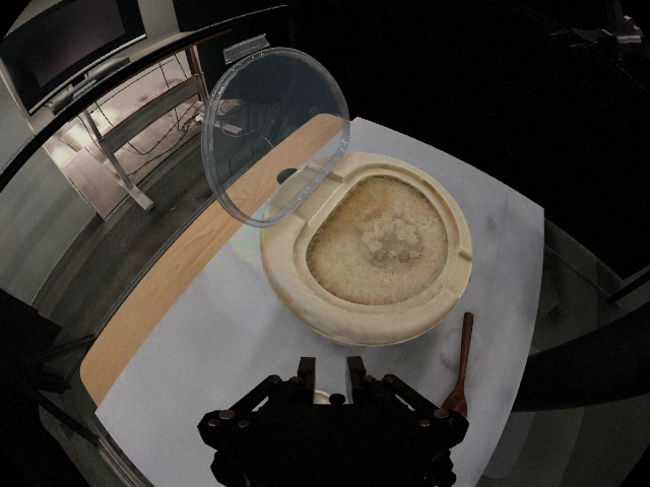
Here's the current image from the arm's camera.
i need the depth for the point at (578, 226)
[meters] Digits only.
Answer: 1.146
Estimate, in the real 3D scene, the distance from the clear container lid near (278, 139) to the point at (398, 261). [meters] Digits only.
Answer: 0.144
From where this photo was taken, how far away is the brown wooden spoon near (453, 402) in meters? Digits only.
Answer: 0.262
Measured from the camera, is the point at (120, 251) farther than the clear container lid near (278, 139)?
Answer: yes
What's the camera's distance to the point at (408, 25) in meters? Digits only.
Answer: 0.925
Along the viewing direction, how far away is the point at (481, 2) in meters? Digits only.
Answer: 0.636
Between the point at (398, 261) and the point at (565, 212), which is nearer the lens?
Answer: point at (398, 261)
